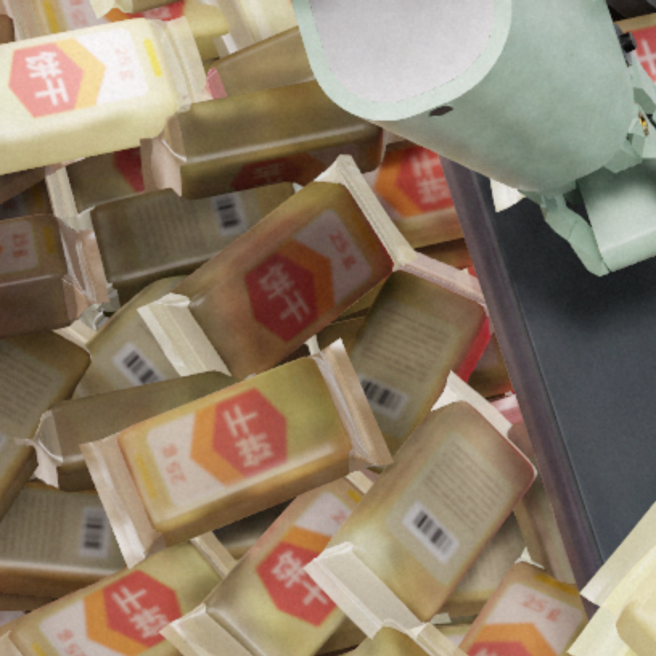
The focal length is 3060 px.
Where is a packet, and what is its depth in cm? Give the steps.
Pixel: (200, 320)
Endpoints: (172, 363), (380, 204)
Size in the image = √((380 − 172)² + (363 − 204)²) = 262 px
Physical size ≈ 8.6 cm
Distance = focal length × physical size / size in the image = 3060 × 8.6 / 262 = 100.4 cm
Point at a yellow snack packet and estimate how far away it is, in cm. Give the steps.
Pixel: (29, 129)
Endpoints: (53, 33), (79, 159)
Size in the image = √((79 − 53)² + (159 − 33)²) = 129 px
Physical size ≈ 4.1 cm
Distance = focal length × physical size / size in the image = 3060 × 4.1 / 129 = 97.3 cm
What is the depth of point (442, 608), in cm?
97.1
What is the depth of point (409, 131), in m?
0.621
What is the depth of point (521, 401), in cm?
83.0
